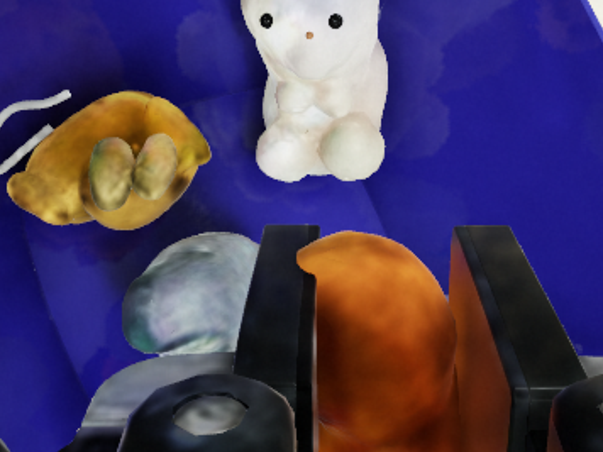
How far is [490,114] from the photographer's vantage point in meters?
0.250

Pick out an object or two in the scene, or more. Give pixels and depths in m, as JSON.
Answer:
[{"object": "golden-brown plush", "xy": [119, 165], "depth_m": 0.200}, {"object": "white plush toy", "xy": [302, 29], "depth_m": 0.219}]

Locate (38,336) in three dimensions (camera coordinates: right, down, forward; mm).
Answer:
(-72, 30, 235)

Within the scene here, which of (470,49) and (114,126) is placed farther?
(470,49)

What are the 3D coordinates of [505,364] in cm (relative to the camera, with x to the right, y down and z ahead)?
(1.7, 1.2, 7.0)

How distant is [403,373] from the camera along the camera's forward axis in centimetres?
8.7

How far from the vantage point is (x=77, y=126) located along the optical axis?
22.2 cm

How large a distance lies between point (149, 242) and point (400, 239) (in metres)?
0.080

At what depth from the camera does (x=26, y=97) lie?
0.234 m

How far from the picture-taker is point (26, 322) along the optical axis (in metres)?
0.233

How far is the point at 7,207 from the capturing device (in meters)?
0.240

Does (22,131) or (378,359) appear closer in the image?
(378,359)

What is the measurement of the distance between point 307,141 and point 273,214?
0.099ft

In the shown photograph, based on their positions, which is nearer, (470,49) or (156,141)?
(156,141)

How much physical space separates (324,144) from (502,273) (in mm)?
162

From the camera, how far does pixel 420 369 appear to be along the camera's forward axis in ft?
0.288

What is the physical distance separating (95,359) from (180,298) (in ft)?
0.147

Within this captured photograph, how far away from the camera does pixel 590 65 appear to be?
0.736ft
